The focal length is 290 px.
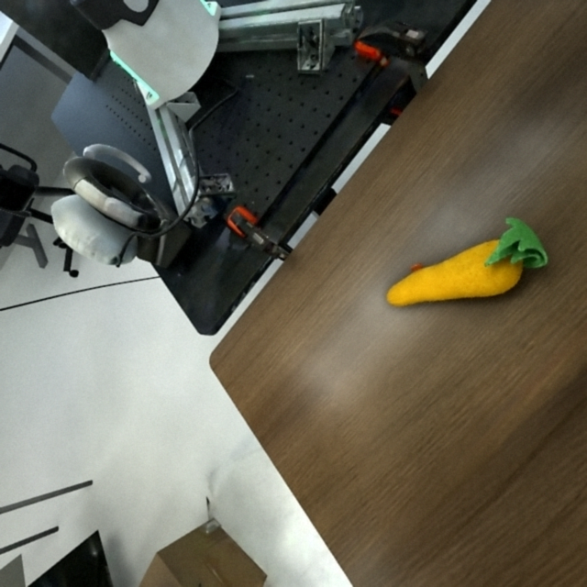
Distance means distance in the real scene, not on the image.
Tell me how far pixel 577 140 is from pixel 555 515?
0.992ft

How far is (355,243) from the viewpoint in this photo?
0.34 m

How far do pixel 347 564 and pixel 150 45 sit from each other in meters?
0.65

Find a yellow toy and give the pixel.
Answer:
[513,251]

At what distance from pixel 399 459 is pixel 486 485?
0.07 metres

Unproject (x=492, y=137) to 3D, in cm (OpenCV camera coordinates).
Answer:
(19.6, -15.4, 29.0)

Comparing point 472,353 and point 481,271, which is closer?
point 481,271

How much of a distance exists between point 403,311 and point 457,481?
150mm

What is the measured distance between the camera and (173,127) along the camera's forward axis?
462 mm

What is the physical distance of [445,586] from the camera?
0.23 meters

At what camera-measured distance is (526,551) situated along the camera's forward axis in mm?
217

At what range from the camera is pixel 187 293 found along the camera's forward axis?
1.453ft

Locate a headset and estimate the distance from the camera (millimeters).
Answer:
[96, 224], 367 millimeters

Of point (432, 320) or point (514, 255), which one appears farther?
point (432, 320)

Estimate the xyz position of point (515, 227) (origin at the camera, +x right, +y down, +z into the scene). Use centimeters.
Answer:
(16.3, -4.8, 21.7)

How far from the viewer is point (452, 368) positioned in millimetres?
264

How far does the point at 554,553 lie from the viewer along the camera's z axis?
210mm

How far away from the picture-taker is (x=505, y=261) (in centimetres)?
23.0
